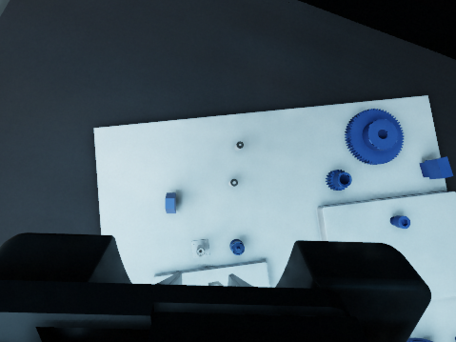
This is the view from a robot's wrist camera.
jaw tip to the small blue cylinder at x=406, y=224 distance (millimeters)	233
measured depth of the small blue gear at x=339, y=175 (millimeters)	286
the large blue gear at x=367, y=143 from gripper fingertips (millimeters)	238
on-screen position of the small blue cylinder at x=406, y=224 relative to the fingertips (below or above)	above
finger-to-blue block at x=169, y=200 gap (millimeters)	123
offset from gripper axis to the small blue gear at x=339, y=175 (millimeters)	right 134, then down 14
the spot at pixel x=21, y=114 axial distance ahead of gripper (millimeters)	185
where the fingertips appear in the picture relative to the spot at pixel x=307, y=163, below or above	below
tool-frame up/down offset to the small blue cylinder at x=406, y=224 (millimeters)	down 53
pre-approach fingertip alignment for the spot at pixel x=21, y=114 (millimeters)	left 206, then up 37
